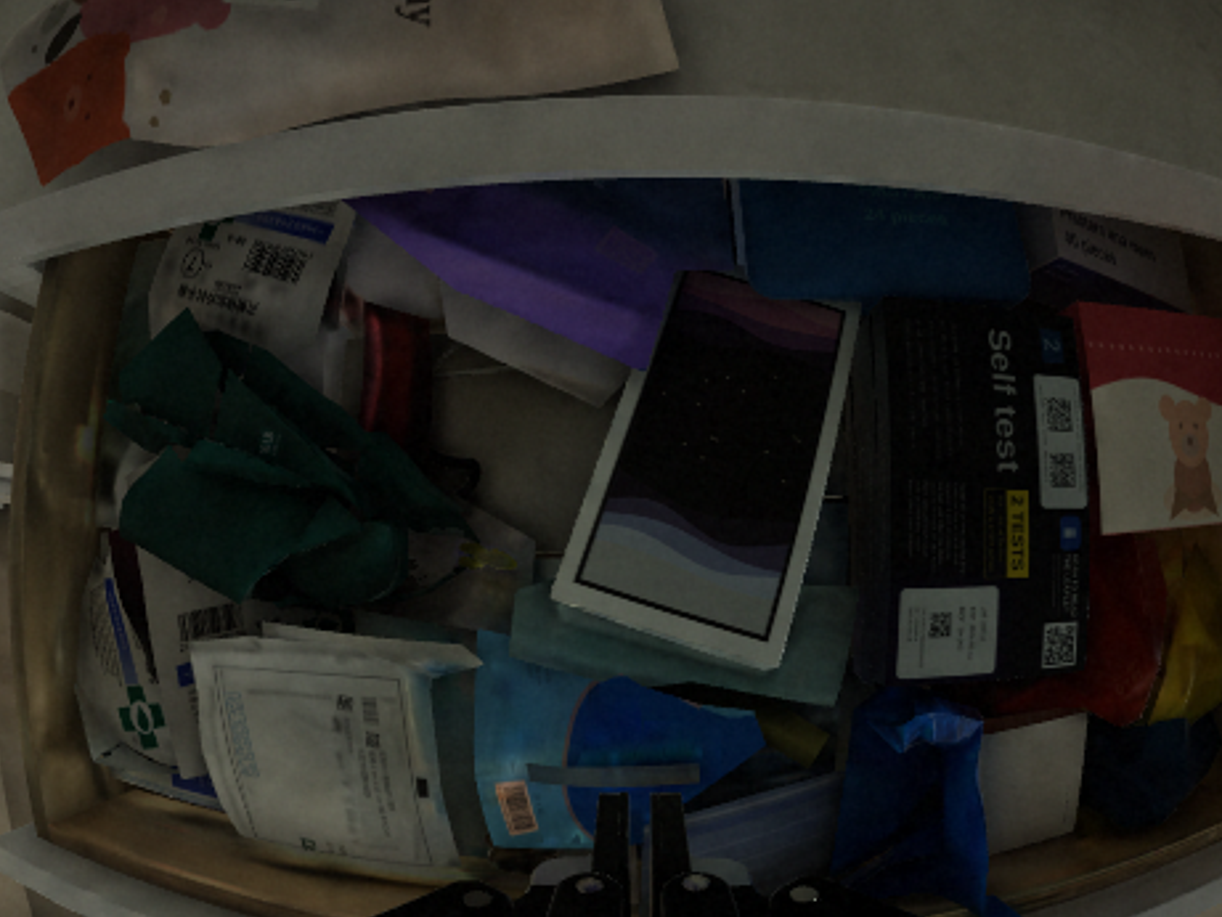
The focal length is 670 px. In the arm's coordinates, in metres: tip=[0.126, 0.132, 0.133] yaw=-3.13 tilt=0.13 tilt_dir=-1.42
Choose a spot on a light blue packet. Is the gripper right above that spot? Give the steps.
Light blue packet: pixel (534, 746)
Going straight down, the gripper lands at: (642, 710)
Error right in the picture ≈ -0.047 m
Error up in the picture ≈ -0.018 m
Picture right, in the arm's axes = (cos(yaw), sin(yaw)) = (cos(-3.13), sin(-3.13)) = (-1.000, -0.012)
Picture up, in the arm's axes = (-sin(yaw), cos(yaw)) = (0.012, -1.000)
Move = error right × picture right + error up × picture up = -0.047 × (-1.000, -0.012) + (-0.018) × (0.012, -1.000) = (0.047, 0.019) m
Goal = tip + move = (0.126, 0.132) + (0.047, 0.019) = (0.173, 0.151) m
Length of the move = √(0.047² + 0.019²) = 0.051 m
Lined up (within 0.02 m)? 0.051 ≥ 0.02, so no
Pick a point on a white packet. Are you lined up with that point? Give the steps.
White packet: pixel (375, 793)
Going straight down, the gripper lands at: (642, 710)
Error right in the picture ≈ -0.125 m
Error up in the picture ≈ -0.050 m
Picture right, in the arm's axes = (cos(yaw), sin(yaw)) = (cos(-3.13), sin(-3.13)) = (-1.000, -0.012)
Picture up, in the arm's axes = (-sin(yaw), cos(yaw)) = (0.012, -1.000)
Move = error right × picture right + error up × picture up = -0.125 × (-1.000, -0.012) + (-0.050) × (0.012, -1.000) = (0.124, 0.052) m
Goal = tip + move = (0.126, 0.132) + (0.124, 0.052) = (0.250, 0.184) m
Length of the move = √(0.124² + 0.052²) = 0.134 m
Lined up (within 0.02 m)? 0.134 ≥ 0.02, so no
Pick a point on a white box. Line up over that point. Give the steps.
White box: pixel (724, 473)
Going straight down, the gripper lands at: (642, 710)
Error right in the picture ≈ 0.034 m
Error up in the picture ≈ 0.101 m
Picture right, in the arm's axes = (cos(yaw), sin(yaw)) = (cos(-3.13), sin(-3.13)) = (-1.000, -0.012)
Picture up, in the arm's axes = (-sin(yaw), cos(yaw)) = (0.012, -1.000)
Move = error right × picture right + error up × picture up = 0.034 × (-1.000, -0.012) + 0.101 × (0.012, -1.000) = (-0.033, -0.101) m
Goal = tip + move = (0.126, 0.132) + (-0.033, -0.101) = (0.093, 0.031) m
Length of the move = √((-0.033)² + (-0.101)²) = 0.106 m
Lined up before the move (within 0.02 m)? 0.106 ≥ 0.02, so no
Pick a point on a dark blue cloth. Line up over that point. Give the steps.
Dark blue cloth: pixel (1143, 780)
Going straight down, the gripper lands at: (642, 710)
Error right in the picture ≈ 0.274 m
Error up in the picture ≈ -0.071 m
Picture right, in the arm's axes = (cos(yaw), sin(yaw)) = (cos(-3.13), sin(-3.13)) = (-1.000, -0.012)
Picture up, in the arm's axes = (-sin(yaw), cos(yaw)) = (0.012, -1.000)
Move = error right × picture right + error up × picture up = 0.274 × (-1.000, -0.012) + (-0.071) × (0.012, -1.000) = (-0.275, 0.068) m
Goal = tip + move = (0.126, 0.132) + (-0.275, 0.068) = (-0.149, 0.200) m
Length of the move = √((-0.275)² + 0.068²) = 0.283 m
Lined up before the move (within 0.02 m)? 0.283 ≥ 0.02, so no
